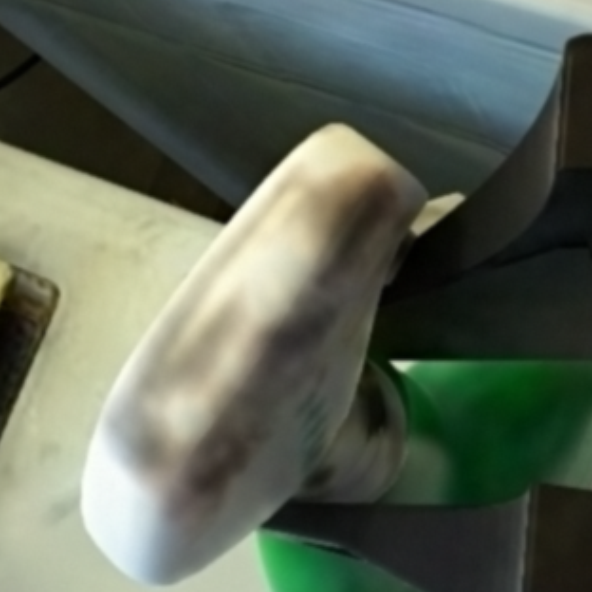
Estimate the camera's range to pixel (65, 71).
101.9 cm.
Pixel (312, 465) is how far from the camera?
25.6 cm.
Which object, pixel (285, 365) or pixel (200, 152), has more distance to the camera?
Pixel (200, 152).
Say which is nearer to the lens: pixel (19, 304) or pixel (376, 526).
Pixel (376, 526).
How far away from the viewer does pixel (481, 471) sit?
32.4 cm.
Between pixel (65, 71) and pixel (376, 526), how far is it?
81.8 cm.
